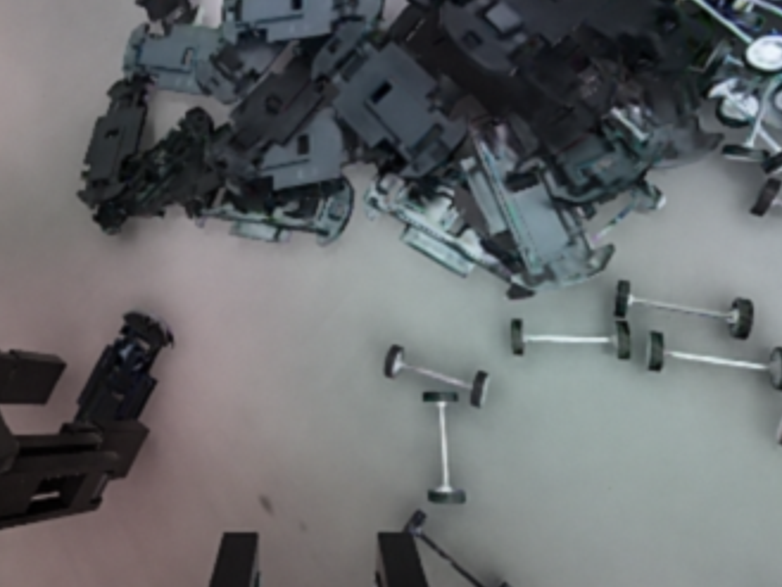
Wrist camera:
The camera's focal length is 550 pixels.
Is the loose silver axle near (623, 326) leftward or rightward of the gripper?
right
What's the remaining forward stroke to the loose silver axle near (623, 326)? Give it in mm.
about 36 mm
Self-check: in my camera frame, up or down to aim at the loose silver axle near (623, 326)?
up
